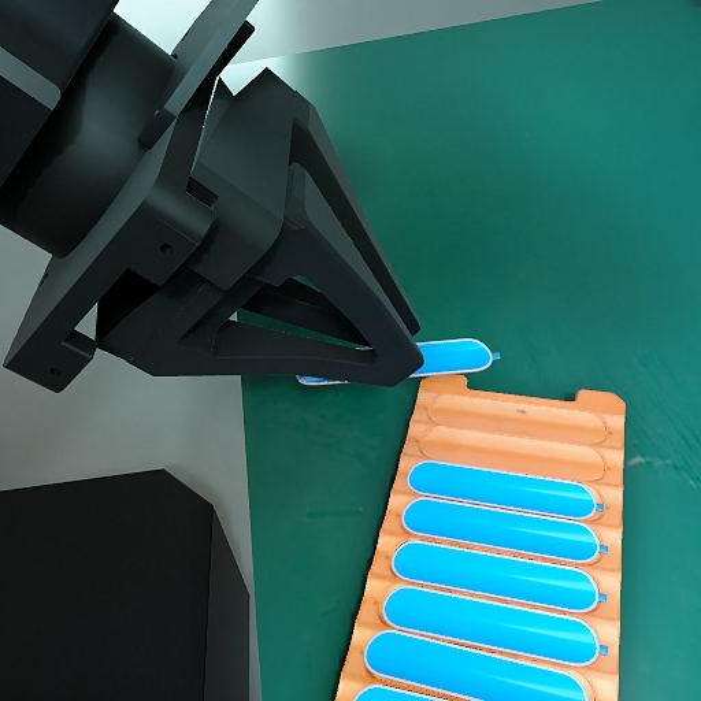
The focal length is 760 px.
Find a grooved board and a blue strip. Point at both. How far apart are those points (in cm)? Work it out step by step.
Grooved board: at (544, 448), depth ≈ 26.3 cm
Blue strip: at (452, 349), depth ≈ 24.0 cm
Gap in the image plane ≈ 4.9 cm
Depth gap = 26.3 - 24.0 = 2.3 cm
Straight-line distance = √(gap in the image plane² + depth gap²) = √(4.9² + 2.3²) = 5.4 cm
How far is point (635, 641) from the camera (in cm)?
22.5
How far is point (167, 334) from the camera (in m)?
0.189
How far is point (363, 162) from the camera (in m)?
0.436
